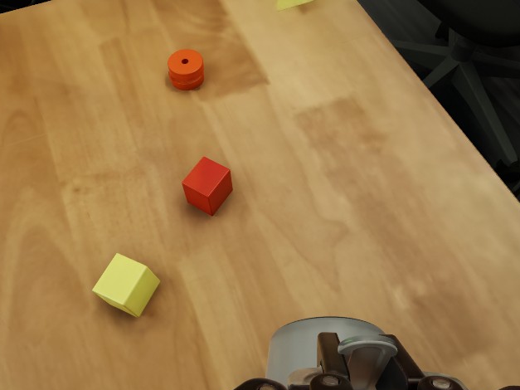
Prompt: Am I, at my fingertips, closer than 0.3 metres to the red cube @ column 211, row 180?
Response: Yes

